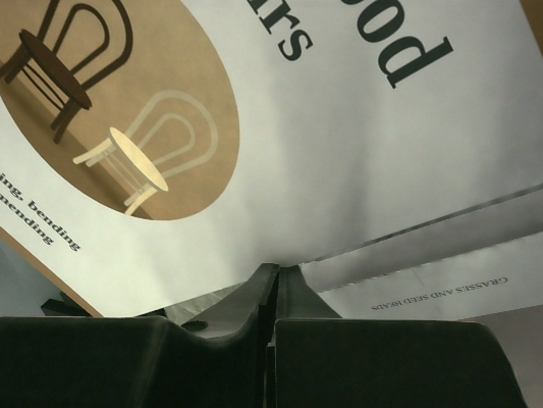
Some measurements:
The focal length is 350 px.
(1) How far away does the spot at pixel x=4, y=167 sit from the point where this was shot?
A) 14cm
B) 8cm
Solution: A
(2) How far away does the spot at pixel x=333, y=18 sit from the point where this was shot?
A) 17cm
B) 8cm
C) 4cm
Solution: B
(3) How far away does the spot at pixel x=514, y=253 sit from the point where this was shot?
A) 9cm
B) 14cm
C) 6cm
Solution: B
